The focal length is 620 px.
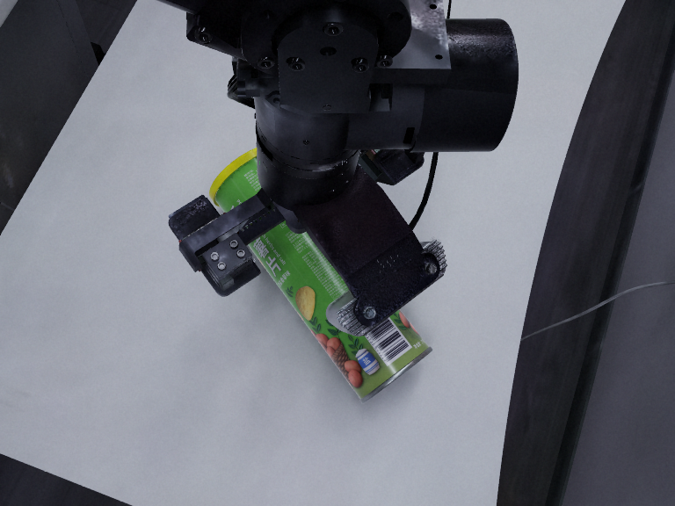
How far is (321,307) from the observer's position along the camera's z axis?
1.526 feet

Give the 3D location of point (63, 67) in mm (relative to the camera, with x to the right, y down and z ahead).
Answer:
(-392, -266, 894)

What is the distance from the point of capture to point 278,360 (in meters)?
0.51

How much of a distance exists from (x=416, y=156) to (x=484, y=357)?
0.684ft

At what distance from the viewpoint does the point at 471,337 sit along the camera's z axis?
1.739ft

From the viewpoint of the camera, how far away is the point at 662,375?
0.93 metres

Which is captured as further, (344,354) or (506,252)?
(506,252)

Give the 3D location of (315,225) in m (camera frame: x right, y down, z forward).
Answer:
(-0.012, -0.015, 0.348)

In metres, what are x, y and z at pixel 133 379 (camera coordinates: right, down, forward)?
(-0.162, 0.101, 0.497)

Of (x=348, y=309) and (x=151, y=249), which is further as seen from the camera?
(x=151, y=249)

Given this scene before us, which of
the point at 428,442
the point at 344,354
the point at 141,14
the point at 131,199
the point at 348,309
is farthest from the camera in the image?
the point at 141,14

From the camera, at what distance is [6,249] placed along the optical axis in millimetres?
520

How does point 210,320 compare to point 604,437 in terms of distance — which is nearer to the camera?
point 210,320

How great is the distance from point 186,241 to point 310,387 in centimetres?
20.2

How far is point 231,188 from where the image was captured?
48.8 cm

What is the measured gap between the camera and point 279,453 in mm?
489

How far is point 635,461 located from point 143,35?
86.0cm

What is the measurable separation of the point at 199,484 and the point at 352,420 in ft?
0.42

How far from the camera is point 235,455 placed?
0.49 m

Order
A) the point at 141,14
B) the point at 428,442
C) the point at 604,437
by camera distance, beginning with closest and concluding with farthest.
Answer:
1. the point at 428,442
2. the point at 141,14
3. the point at 604,437

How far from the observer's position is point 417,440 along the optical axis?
1.643 ft

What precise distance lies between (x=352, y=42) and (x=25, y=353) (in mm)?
410

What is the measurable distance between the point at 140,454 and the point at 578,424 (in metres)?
0.88
